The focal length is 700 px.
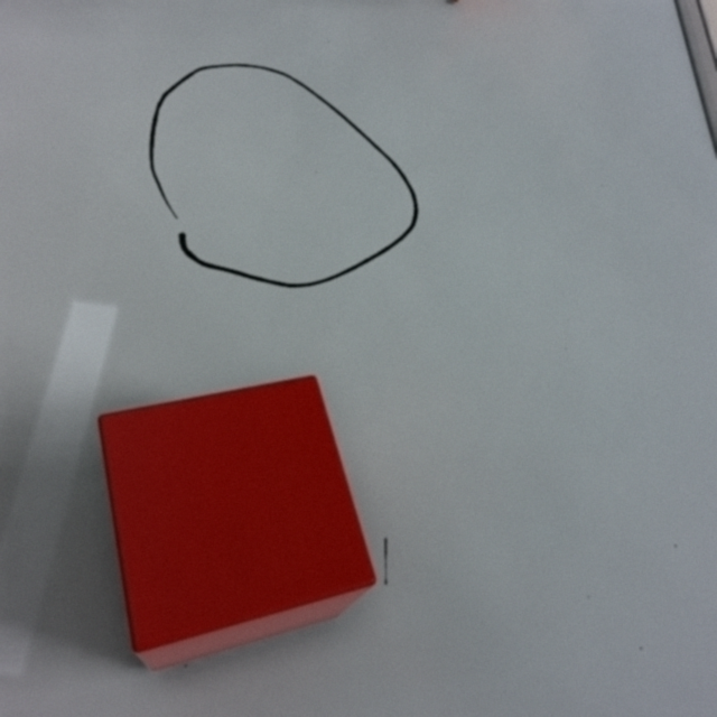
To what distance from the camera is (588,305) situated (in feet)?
0.844

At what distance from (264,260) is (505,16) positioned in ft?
0.607

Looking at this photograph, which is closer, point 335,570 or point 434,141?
point 335,570

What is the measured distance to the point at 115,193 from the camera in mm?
241

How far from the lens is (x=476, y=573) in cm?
20.3

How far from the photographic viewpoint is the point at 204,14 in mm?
290

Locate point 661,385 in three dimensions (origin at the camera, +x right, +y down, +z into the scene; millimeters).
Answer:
(107, 10, 247)

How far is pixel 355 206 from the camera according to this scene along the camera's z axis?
258mm

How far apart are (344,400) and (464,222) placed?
90 mm

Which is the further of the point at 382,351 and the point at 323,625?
the point at 382,351

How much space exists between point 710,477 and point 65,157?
0.245 meters

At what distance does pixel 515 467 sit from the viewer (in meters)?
0.221

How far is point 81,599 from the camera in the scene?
0.180m

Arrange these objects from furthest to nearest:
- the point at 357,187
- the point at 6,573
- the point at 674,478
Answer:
the point at 357,187 > the point at 674,478 > the point at 6,573

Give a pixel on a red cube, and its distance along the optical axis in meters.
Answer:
(252, 517), 0.147 meters

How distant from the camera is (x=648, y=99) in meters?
0.320

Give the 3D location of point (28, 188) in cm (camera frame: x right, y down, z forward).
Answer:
(-11.1, -5.7, 23.5)

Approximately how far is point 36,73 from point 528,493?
0.230 meters
